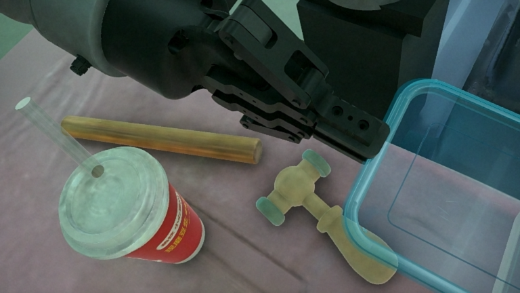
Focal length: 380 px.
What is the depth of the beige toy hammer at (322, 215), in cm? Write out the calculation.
True size ≈ 12.2 cm
Opposite edges: (279, 172), (387, 280)
Size in pixels = sqrt((387 - 279)^2 + (280 - 172)^2) = 153 px
Depth = focal length * true size / size in pixels = 380 * 12.2 / 153 = 30.3 cm
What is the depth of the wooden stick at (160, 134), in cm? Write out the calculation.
True size ≈ 2.5 cm
Opposite edges: (159, 149), (162, 126)
Size in pixels = sqrt((162 - 159)^2 + (149 - 126)^2) = 23 px
Depth = focal length * true size / size in pixels = 380 * 2.5 / 23 = 41.3 cm
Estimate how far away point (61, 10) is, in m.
0.22
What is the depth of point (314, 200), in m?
0.34
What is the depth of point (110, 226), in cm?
25.9
